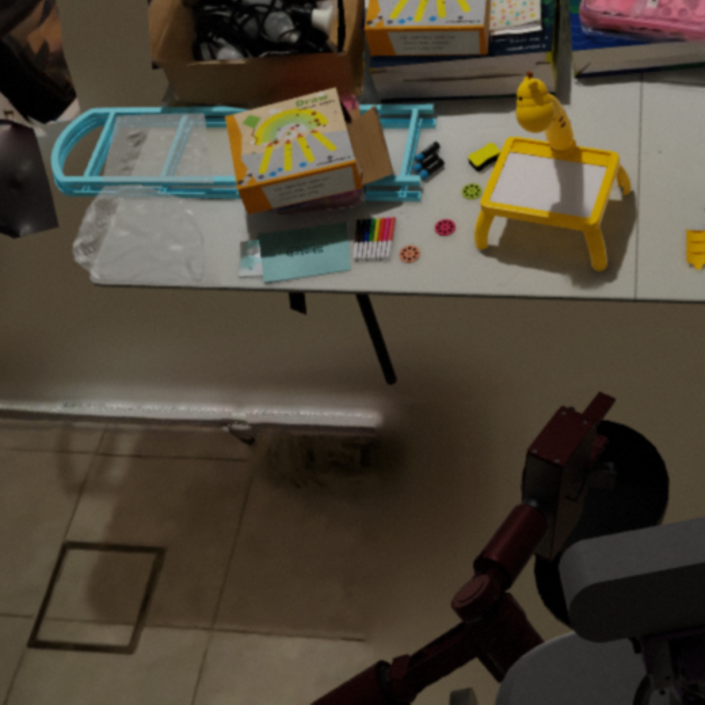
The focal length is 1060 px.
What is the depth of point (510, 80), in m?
1.844
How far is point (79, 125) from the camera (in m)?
1.927
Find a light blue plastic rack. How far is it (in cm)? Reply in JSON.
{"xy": [96, 179], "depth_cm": 183.2}
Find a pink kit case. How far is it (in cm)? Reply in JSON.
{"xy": [639, 10], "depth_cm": 180.4}
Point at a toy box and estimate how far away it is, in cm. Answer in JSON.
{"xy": [430, 25], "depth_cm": 177.3}
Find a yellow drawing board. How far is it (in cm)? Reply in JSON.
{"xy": [536, 191], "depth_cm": 162.4}
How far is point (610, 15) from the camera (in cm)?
179.4
